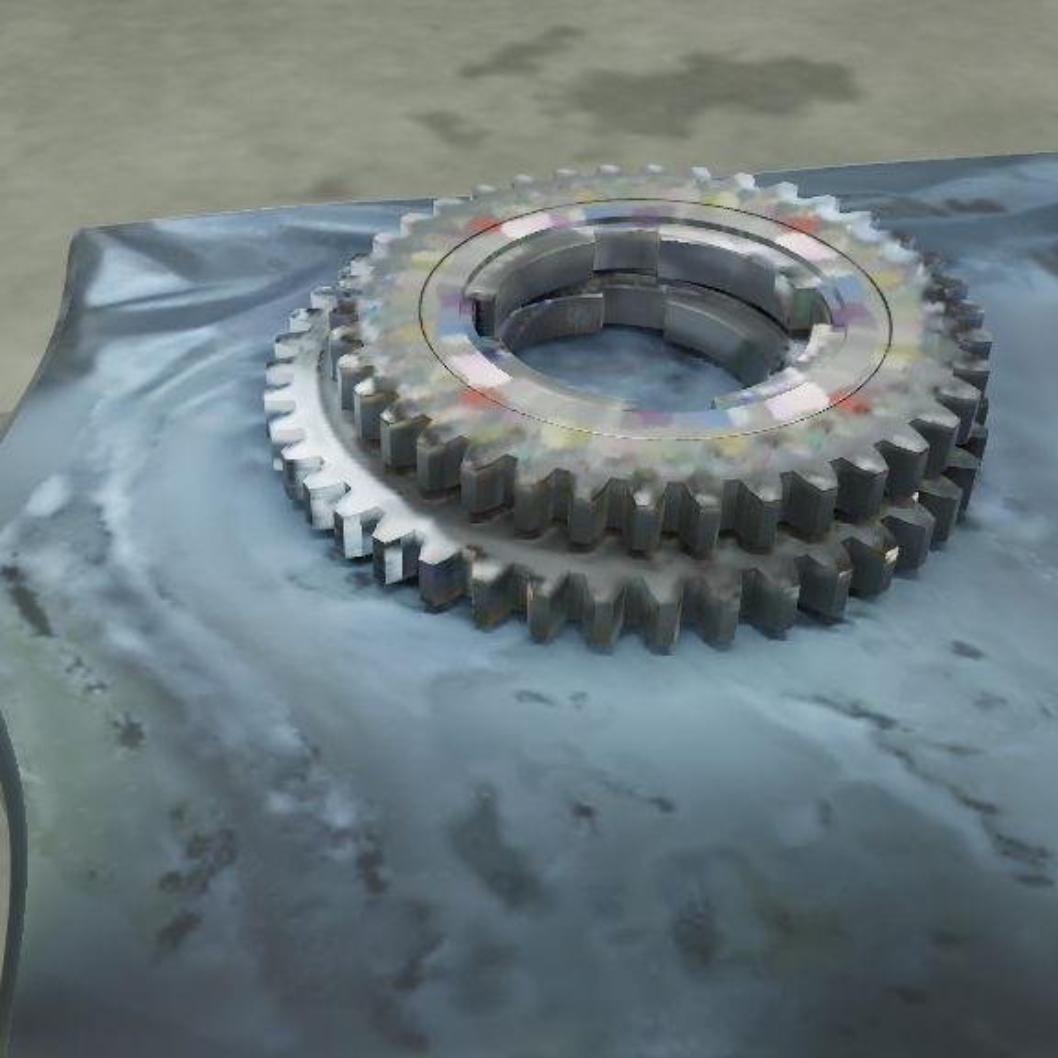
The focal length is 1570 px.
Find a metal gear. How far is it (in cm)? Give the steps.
Position in the image: (513, 443)
Edge pixels: (330, 358), (987, 358)
Apparent size = 987 - 330 = 657 px
Physical size ~ 9.2 cm
Distance = focal length * physical size / apparent size = 1570 * 9.2 / 657 = 22.0 cm
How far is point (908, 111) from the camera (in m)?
1.91
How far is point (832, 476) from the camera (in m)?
0.20
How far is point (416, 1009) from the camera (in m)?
0.16
